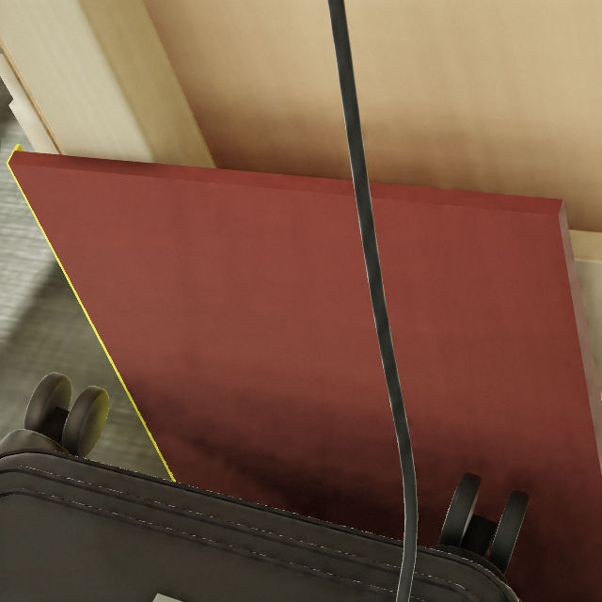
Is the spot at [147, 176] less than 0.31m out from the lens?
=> No.
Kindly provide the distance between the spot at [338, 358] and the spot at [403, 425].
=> 0.164m.
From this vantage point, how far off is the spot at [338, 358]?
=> 0.754m.
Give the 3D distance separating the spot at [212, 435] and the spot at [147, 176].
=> 0.230m.
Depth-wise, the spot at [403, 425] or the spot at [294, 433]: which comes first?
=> The spot at [403, 425].
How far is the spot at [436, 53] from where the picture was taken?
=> 0.637m.
